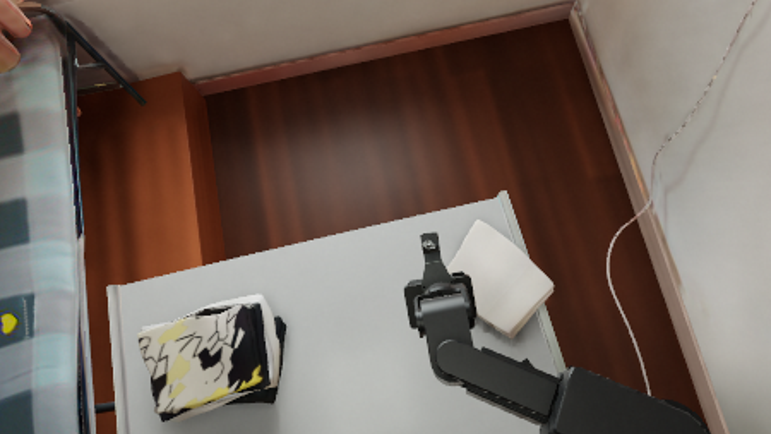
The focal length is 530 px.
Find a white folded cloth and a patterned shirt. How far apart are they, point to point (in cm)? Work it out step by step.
White folded cloth: pixel (496, 299), depth ≈ 101.9 cm
Patterned shirt: pixel (228, 343), depth ≈ 93.0 cm
Difference across the image ≈ 48.4 cm
Depth difference = 101.9 - 93.0 = 8.9 cm
Total distance = √(difference across the image² + depth difference²) = √(48.4² + 8.9²) = 49.2 cm
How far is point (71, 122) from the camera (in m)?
1.29
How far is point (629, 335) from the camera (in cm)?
171.9
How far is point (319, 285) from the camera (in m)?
1.06
